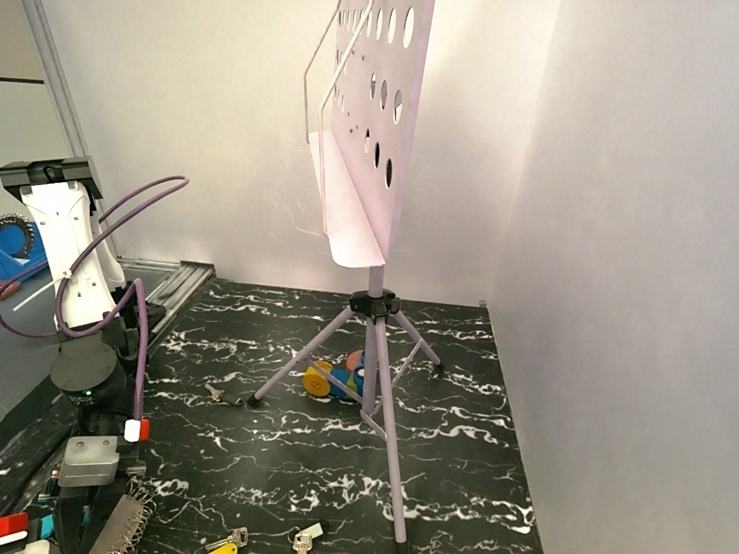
I need to know if the pale music stand @ (x=380, y=179) is closer than 40 centimeters to the camera.
=> Yes
I need to know if the ring-edged oval disc @ (x=123, y=522) is closer than 20 centimeters to the camera.
=> No
I need to know if the point at (x=178, y=415) is closer than 100 centimeters to the camera.
=> Yes
I need to know if the point at (x=0, y=507) is closer than 100 centimeters to the camera.
=> Yes
I need to know if the point at (x=219, y=526) is closer than 35 centimeters to the camera.
=> No
I need to know if the point at (x=418, y=511) is closer than 30 centimeters to the camera.
=> No
